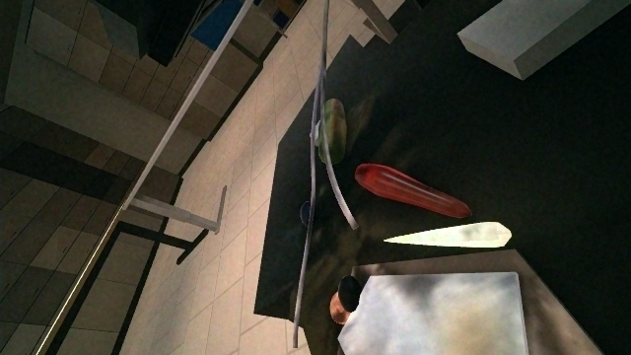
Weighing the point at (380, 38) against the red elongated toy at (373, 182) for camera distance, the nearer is the red elongated toy at (373, 182).
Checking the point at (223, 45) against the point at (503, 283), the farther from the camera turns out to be the point at (223, 45).
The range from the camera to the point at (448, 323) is 19.0 centimetres.
